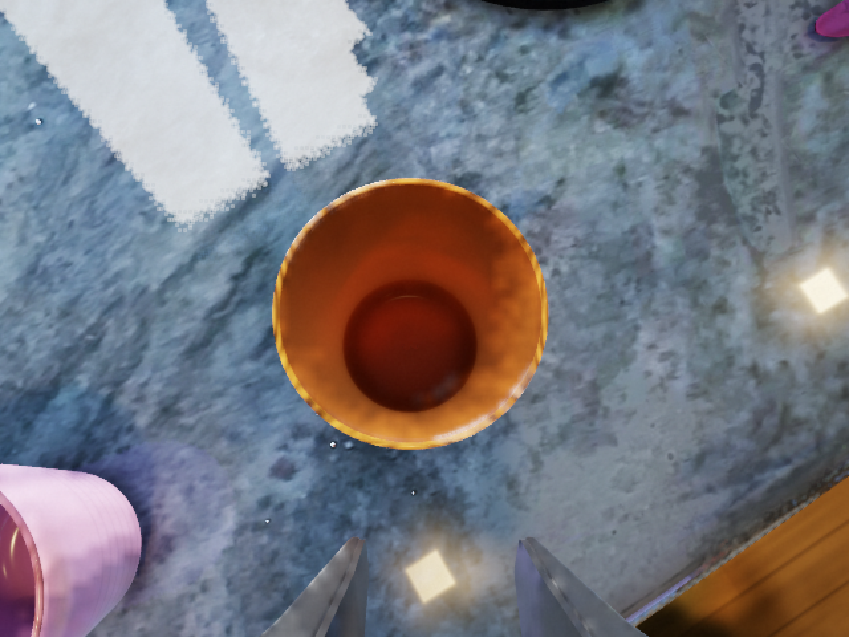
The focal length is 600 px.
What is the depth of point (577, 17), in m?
0.277
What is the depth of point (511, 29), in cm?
27.5
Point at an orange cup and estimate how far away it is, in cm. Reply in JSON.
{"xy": [399, 358], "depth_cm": 24.5}
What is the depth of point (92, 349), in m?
0.245
